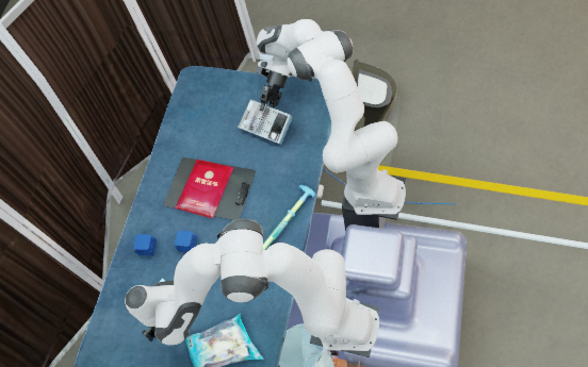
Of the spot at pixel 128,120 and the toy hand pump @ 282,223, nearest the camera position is the toy hand pump @ 282,223.
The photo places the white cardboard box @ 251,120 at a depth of 2.5 metres.
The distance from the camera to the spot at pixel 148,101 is 2.9 metres.
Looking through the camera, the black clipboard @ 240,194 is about 2.4 metres away.
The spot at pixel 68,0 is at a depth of 2.2 metres.
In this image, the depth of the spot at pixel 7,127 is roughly 2.1 metres.
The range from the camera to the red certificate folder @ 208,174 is 2.5 metres.
